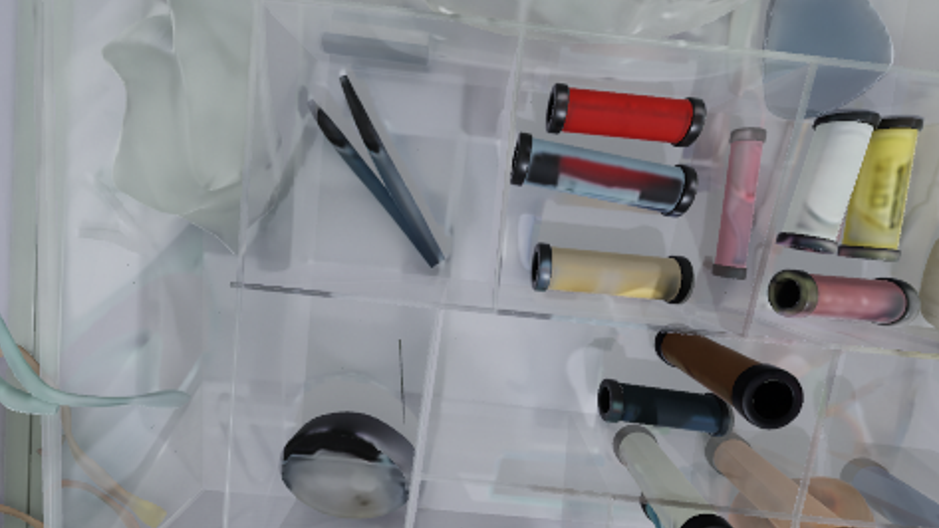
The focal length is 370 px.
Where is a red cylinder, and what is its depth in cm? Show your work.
Pixel: (624, 114)
Edge pixels: (548, 107), (704, 123)
Apparent size = √((704 - 548)² + (123 - 107)²) = 157 px
Real size ≈ 5.7 cm
Depth = focal length · real size / apparent size = 370 · 5.7 / 157 = 13.4 cm
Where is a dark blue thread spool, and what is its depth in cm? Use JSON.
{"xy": [662, 407], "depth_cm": 14.8}
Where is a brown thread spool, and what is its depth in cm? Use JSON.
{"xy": [737, 376], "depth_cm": 11.3}
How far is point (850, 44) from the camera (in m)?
0.139
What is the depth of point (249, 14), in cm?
11.9
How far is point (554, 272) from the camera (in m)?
0.141
